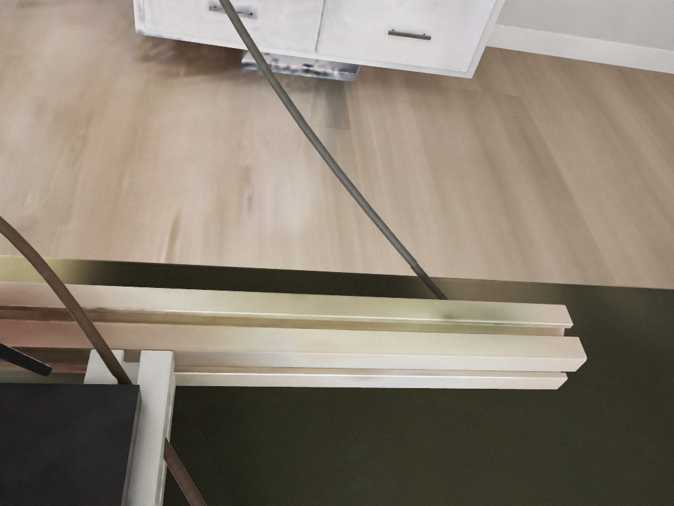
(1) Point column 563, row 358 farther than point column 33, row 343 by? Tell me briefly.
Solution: It's 5.2 cm farther away.
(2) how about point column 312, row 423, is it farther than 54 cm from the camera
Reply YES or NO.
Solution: NO
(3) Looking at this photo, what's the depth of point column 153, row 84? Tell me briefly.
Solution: Its depth is about 168.5 cm.
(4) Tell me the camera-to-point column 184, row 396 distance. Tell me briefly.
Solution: It's roughly 30.0 cm from the lens.
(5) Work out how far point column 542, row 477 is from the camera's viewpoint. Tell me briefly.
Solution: It's roughly 30.7 cm from the lens.
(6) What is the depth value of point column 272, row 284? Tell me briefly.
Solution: It's 35.9 cm away.
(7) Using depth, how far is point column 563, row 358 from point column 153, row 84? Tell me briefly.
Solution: It comes to 162.7 cm.
